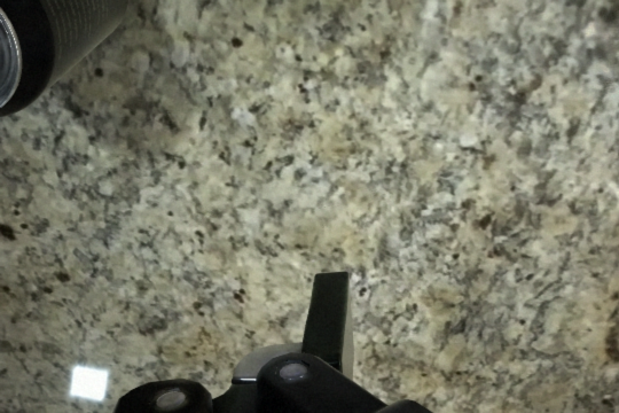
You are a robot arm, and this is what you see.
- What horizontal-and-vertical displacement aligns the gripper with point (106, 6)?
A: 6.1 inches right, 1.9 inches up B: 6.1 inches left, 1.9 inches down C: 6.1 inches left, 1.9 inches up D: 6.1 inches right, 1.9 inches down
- C: 6.1 inches left, 1.9 inches up
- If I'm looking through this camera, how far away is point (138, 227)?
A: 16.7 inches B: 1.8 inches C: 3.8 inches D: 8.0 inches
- A: 16.7 inches
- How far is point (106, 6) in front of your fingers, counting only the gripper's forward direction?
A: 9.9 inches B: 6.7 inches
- B: 6.7 inches
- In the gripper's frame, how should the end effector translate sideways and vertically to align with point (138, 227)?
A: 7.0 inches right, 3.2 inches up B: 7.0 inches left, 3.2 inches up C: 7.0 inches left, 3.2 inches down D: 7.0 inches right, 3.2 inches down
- C: 7.0 inches left, 3.2 inches down
